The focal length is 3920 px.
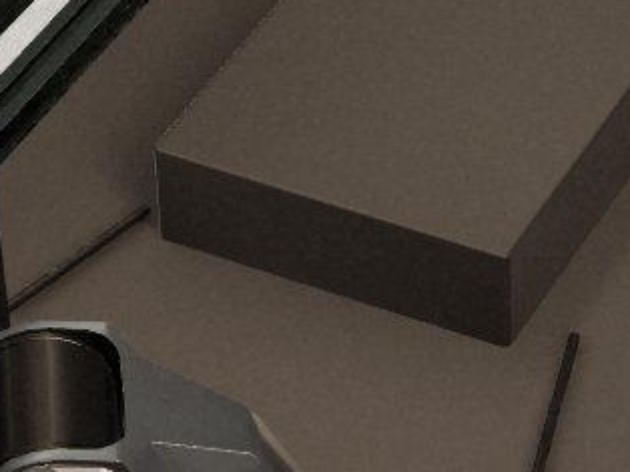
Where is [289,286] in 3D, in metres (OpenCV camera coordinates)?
(-0.015, 0.029, 2.292)

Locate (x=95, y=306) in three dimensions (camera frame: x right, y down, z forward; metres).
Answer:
(-0.128, 0.041, 2.285)

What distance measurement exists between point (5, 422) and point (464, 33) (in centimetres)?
80.0

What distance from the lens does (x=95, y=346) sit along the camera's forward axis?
65.53 inches

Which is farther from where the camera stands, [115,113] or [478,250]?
[115,113]

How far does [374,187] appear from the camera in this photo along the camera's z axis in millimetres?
2249

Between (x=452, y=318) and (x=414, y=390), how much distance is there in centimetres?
5.4

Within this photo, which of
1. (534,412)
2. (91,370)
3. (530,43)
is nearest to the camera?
(91,370)

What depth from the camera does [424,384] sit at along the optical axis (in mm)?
2223

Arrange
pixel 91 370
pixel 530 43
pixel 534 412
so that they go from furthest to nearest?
pixel 530 43, pixel 534 412, pixel 91 370

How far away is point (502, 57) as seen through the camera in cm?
233.8

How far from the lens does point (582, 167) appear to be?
2.270 metres

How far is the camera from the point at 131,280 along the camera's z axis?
7.550 feet

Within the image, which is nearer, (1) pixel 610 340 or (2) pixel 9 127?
(1) pixel 610 340

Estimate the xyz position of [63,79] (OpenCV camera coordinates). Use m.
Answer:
(-0.157, -0.098, 2.454)

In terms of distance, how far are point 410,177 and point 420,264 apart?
5.4 cm

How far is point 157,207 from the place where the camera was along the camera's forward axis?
2.351 m

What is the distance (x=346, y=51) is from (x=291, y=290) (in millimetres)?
157

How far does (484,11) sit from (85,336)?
761mm

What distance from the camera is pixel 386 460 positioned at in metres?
2.177

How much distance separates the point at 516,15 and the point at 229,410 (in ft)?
2.515

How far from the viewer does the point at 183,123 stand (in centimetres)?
230.0

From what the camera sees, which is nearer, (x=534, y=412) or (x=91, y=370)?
(x=91, y=370)
